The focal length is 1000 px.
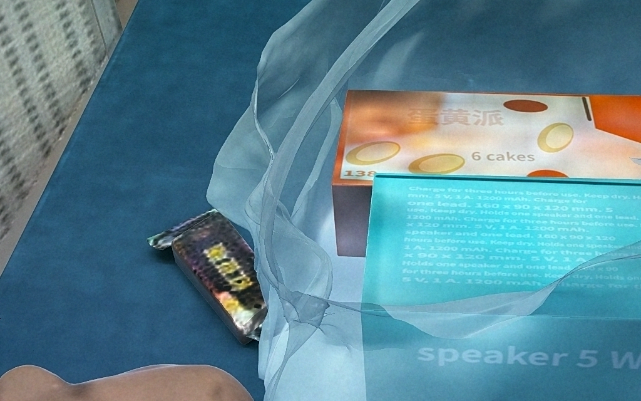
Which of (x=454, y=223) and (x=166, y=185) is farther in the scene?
(x=166, y=185)

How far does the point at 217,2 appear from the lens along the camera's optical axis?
979 mm

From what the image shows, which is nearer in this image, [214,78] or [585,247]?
[585,247]

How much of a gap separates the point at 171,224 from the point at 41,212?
0.105 meters

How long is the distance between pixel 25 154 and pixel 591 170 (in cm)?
56.3

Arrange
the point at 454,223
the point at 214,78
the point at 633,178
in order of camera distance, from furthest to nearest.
1. the point at 214,78
2. the point at 633,178
3. the point at 454,223

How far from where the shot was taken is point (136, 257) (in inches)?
28.56

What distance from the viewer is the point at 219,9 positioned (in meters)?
0.970

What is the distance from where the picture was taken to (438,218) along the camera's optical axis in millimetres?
532

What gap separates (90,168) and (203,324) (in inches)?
7.89

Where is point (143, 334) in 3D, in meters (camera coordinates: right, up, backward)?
(-0.119, -0.090, -0.671)

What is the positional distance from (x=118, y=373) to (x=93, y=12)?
431 mm

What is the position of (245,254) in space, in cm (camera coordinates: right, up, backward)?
(-5.1, -3.7, -68.5)

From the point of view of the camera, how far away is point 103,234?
29.36 inches

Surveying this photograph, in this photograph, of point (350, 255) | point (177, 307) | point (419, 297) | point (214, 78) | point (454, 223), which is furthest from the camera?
point (214, 78)

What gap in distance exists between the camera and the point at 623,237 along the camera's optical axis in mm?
513

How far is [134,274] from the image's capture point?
2.337 feet

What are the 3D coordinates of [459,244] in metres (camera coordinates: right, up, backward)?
(0.072, -0.023, -0.517)

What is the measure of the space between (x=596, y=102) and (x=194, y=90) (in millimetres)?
377

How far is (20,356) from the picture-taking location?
0.664 metres

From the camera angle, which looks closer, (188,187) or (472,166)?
(472,166)

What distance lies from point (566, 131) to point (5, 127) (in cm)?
52.7

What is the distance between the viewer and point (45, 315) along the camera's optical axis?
27.14 inches
